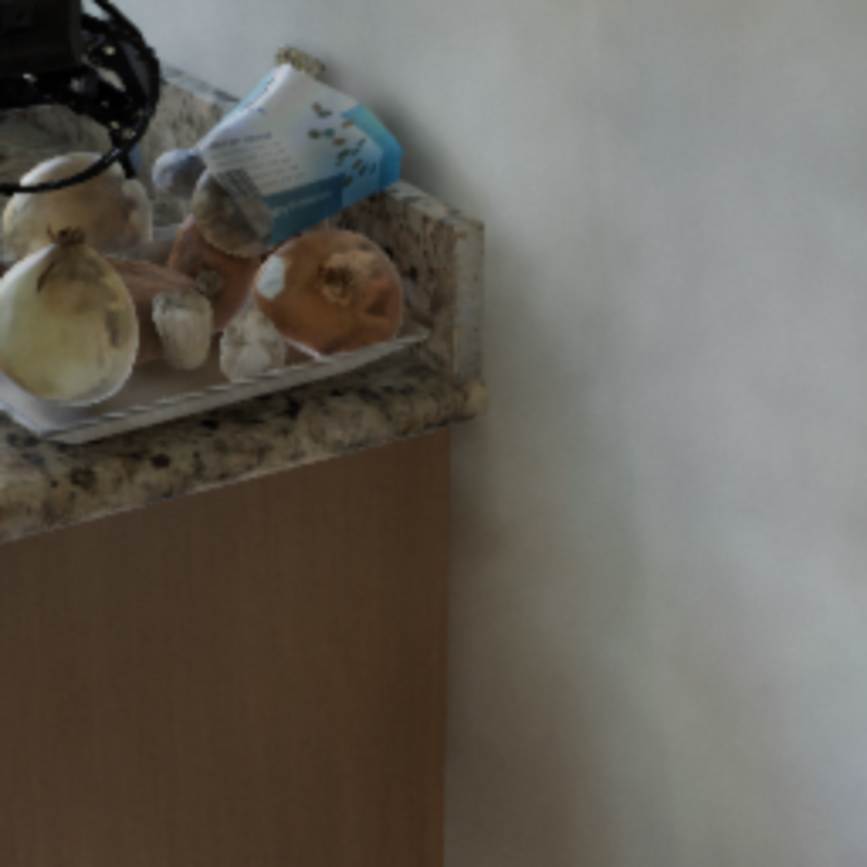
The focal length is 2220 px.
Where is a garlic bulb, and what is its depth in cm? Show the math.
Pixel: (174, 320)
Opposite edges: (186, 288), (186, 369)
Size in the image = 369 - 288 = 81 px
Physical size ≈ 4.9 cm
Distance = focal length * physical size / size in the image = 2220 * 4.9 / 81 = 134.3 cm
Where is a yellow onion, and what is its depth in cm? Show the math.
Pixel: (86, 347)
Opposite edges: (10, 267), (125, 382)
Size in the image = sqrt((125 - 10)^2 + (382 - 267)^2) = 163 px
Physical size ≈ 9.3 cm
Distance = focal length * physical size / size in the image = 2220 * 9.3 / 163 = 126.7 cm
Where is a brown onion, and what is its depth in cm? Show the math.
Pixel: (343, 286)
Opposite edges: (311, 230), (342, 352)
Size in the image = sqrt((342 - 311)^2 + (352 - 230)^2) = 126 px
Physical size ≈ 7.7 cm
Distance = focal length * physical size / size in the image = 2220 * 7.7 / 126 = 135.7 cm
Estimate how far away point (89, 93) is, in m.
1.310
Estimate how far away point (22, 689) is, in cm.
131.0
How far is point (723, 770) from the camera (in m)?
1.273
